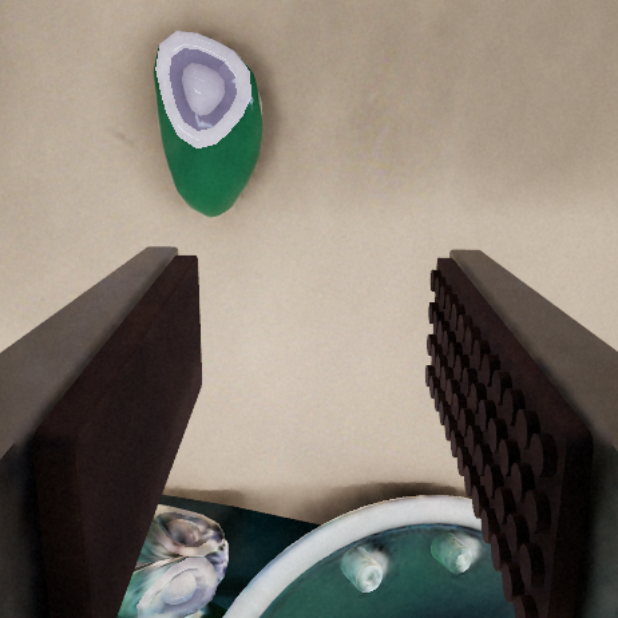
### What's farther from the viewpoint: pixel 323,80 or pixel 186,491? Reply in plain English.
Measured from the camera, the farther of pixel 323,80 and pixel 186,491 is pixel 186,491.

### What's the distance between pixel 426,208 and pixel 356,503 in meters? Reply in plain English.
Measured point to point, pixel 426,208 and pixel 356,503 are 0.101 m apart.

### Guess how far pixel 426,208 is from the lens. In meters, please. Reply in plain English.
From where the picture was taken, pixel 426,208 is about 0.172 m away.

